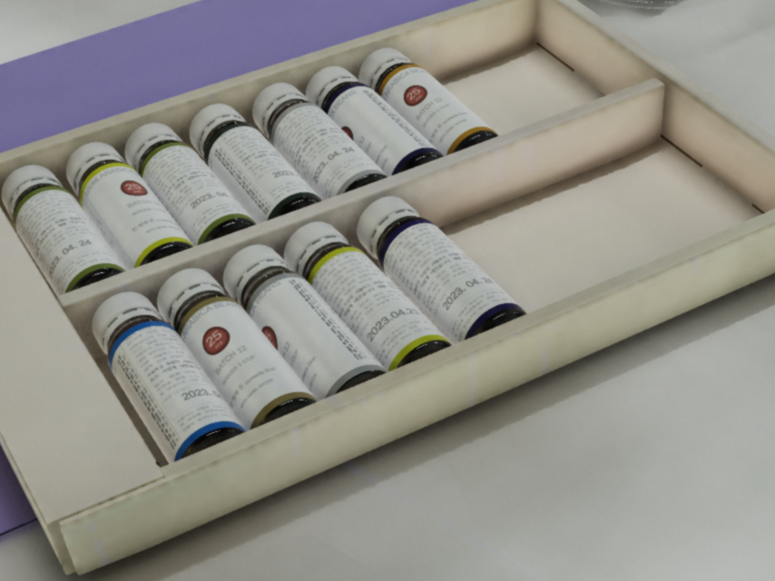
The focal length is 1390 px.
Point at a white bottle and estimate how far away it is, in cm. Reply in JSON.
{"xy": [53, 232], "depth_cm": 47.7}
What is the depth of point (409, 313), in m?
0.435
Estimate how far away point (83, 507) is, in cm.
37.9
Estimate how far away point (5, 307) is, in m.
0.445
